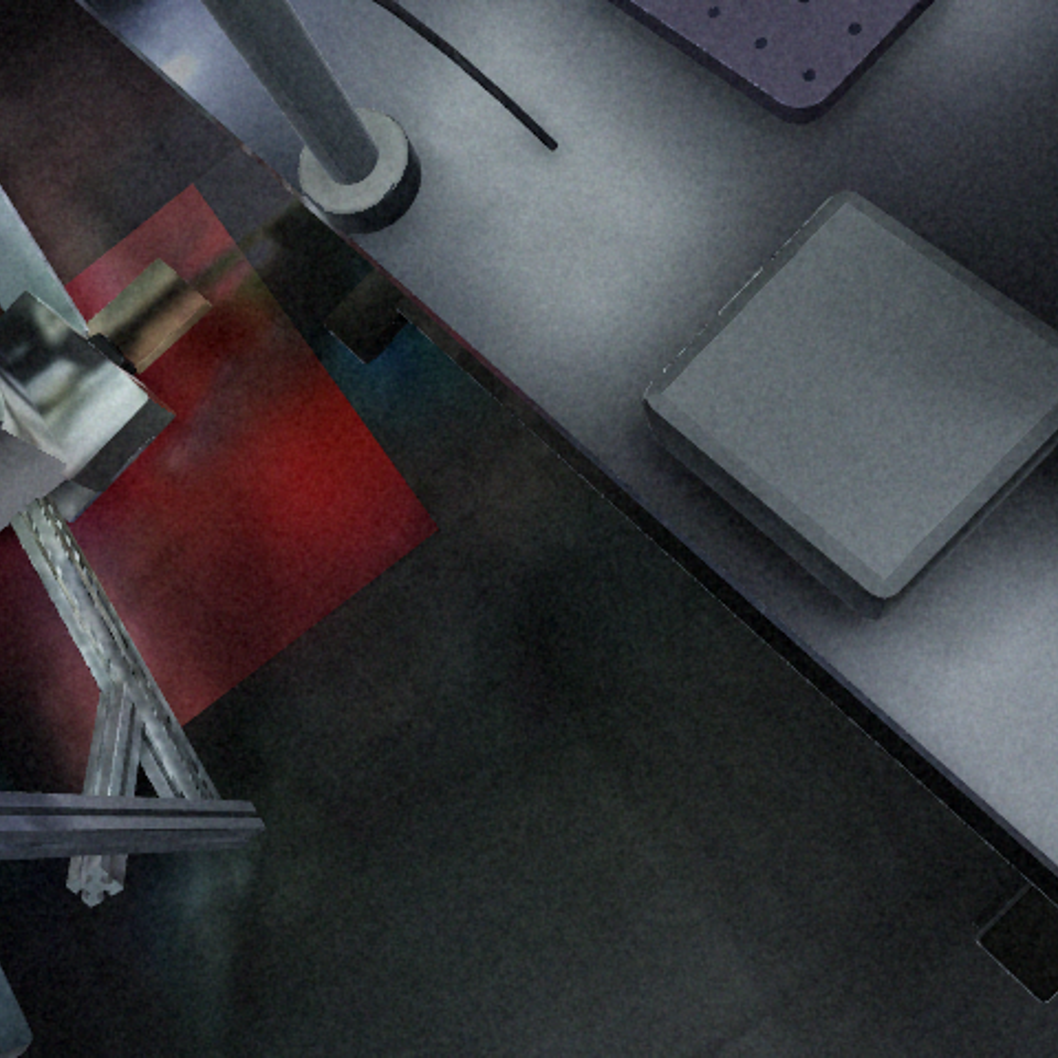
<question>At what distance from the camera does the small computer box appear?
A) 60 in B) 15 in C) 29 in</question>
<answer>B</answer>
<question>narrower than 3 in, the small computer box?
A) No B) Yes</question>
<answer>A</answer>
